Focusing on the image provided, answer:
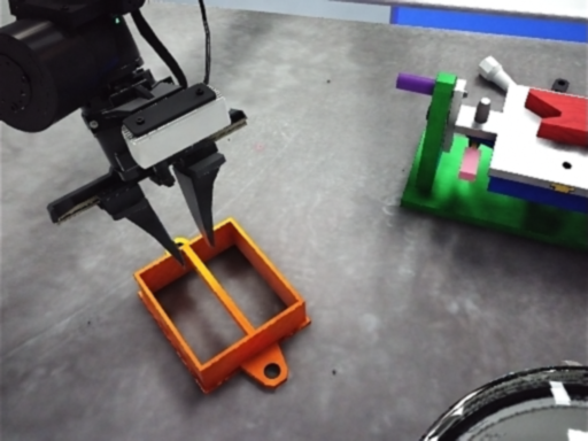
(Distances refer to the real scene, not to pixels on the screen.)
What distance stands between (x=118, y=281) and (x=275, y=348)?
6.51 inches

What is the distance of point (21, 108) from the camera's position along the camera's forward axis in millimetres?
372

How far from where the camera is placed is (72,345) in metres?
0.54

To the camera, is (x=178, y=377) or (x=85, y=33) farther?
(x=178, y=377)

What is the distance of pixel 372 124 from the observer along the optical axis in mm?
686

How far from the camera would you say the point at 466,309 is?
1.773 feet

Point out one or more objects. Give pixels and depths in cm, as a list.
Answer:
- drag box (578, 206): 53.1 cm
- white tapered rod (487, 70): 70.7 cm
- lock pin (409, 85): 55.1 cm
- cope (242, 354): 50.3 cm
- red notched block (558, 108): 53.8 cm
- cotter (472, 156): 55.6 cm

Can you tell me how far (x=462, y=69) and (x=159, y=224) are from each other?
44.2 cm

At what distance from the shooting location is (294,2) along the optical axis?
2143mm

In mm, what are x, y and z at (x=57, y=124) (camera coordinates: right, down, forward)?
(-272, -111, 710)

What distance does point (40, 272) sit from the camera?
585 millimetres

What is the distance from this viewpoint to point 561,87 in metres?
0.69

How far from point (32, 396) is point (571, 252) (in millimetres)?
491

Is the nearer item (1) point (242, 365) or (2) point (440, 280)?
(1) point (242, 365)

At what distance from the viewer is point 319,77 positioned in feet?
2.43

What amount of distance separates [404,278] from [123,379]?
0.26m

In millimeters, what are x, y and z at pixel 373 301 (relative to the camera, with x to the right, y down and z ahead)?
(71, 72, 550)
